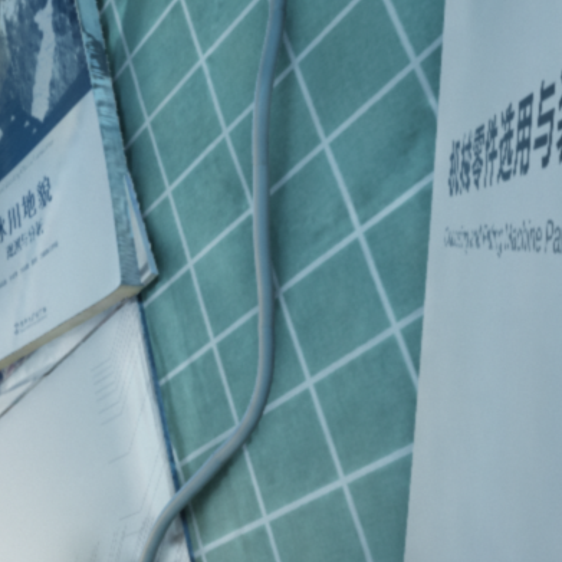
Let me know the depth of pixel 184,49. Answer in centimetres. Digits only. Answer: 40.5
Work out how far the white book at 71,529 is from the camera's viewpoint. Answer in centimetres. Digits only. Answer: 46.3
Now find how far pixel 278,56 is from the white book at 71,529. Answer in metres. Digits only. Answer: 0.272
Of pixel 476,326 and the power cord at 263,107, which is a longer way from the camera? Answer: power cord at 263,107
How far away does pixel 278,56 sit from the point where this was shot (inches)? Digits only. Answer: 13.6
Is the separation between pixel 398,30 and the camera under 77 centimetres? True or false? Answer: True
